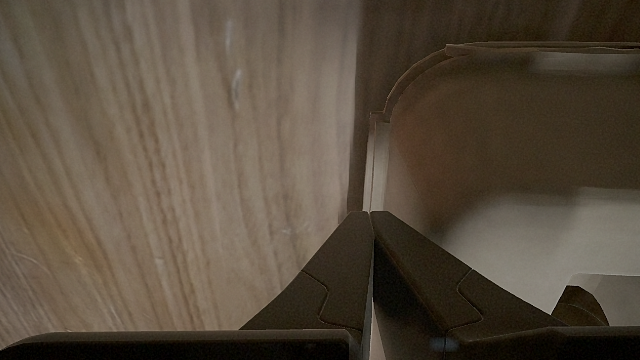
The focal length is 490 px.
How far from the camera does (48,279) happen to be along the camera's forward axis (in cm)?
23.1

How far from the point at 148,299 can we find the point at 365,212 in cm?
16.6

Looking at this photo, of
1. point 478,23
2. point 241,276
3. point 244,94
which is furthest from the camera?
point 241,276

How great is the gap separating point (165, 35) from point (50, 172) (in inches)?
3.14

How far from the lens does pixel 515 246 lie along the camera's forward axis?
0.094 m

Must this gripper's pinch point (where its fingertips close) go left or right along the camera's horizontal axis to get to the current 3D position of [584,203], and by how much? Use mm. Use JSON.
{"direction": "right", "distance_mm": 36}

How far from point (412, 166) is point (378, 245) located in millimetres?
23

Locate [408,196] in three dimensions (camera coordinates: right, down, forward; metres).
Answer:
(0.020, 0.004, 0.110)

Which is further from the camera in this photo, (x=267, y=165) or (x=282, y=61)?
(x=267, y=165)

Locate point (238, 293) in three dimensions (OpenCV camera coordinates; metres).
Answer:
(-0.037, 0.052, 0.226)

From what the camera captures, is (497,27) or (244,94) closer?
(497,27)

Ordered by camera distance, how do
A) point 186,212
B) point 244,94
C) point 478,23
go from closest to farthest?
point 478,23
point 244,94
point 186,212

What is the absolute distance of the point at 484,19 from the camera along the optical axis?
13.6 centimetres

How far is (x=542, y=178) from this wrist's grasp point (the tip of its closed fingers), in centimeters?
3.9

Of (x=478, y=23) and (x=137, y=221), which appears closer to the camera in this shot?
(x=478, y=23)

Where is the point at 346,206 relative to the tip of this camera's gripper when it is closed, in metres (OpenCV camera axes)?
(-0.001, -0.002, 0.075)

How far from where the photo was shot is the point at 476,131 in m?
0.096

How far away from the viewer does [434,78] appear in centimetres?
10.8

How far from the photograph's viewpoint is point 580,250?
3.69 inches

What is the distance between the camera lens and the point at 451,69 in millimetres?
106

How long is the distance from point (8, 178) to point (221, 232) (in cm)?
8.4

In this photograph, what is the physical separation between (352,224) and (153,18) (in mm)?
91

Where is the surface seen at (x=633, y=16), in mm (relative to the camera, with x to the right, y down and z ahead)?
(84, -44, 133)

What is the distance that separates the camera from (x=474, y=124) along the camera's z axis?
9.7 cm

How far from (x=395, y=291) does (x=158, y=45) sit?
0.358ft

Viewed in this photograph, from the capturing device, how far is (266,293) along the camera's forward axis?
0.736 ft

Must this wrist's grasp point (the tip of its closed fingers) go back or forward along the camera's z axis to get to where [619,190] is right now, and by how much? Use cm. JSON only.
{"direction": "back", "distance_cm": 2.4}
